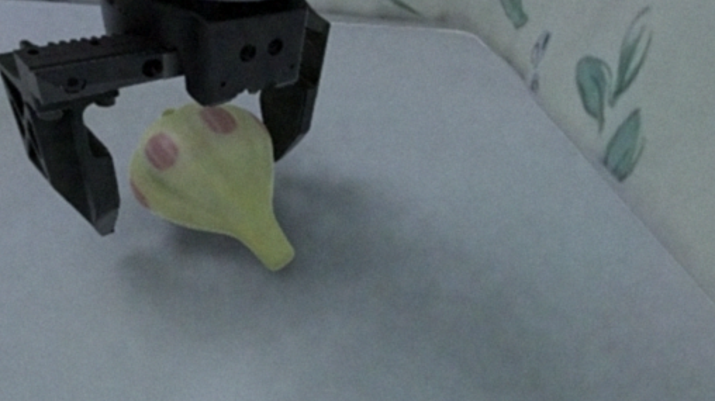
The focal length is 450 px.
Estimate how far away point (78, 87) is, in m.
0.12
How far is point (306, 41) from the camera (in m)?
0.19
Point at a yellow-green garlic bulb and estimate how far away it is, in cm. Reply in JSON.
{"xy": [228, 158], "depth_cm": 17.8}
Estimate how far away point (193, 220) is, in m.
0.18
